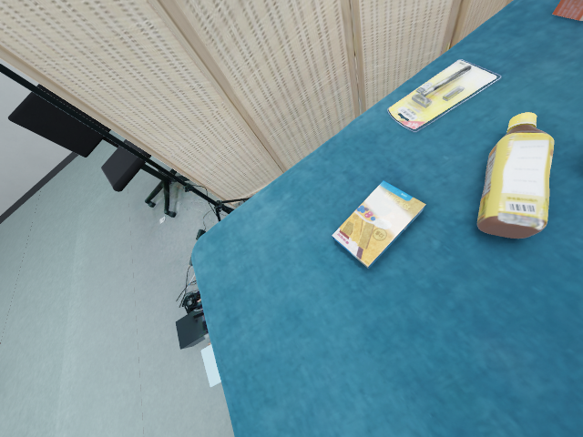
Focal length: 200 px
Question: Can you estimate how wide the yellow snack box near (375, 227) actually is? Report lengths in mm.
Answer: That'd be about 90 mm.

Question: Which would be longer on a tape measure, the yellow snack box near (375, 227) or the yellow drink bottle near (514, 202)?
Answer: Going with the yellow drink bottle.

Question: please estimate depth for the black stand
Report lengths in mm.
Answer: It's about 1056 mm away.

